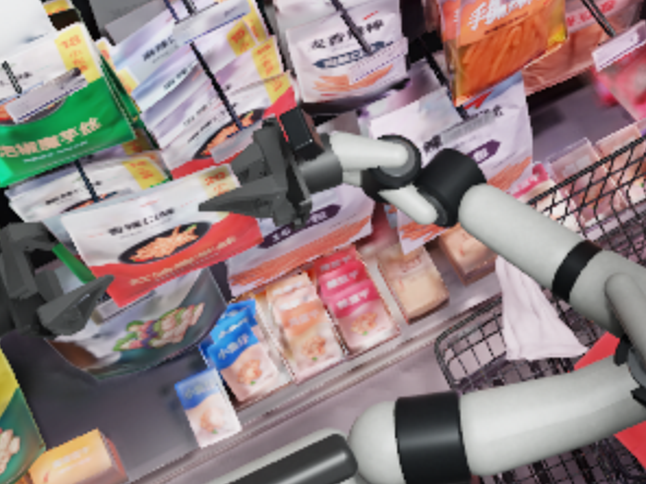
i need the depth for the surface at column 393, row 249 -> 2.77 m
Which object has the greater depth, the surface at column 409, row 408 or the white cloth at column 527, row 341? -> the white cloth at column 527, row 341
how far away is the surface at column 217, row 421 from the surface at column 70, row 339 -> 0.38 m
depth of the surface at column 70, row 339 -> 2.47 m
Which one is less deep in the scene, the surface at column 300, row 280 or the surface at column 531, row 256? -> the surface at column 531, row 256
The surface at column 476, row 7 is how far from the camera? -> 2.07 m
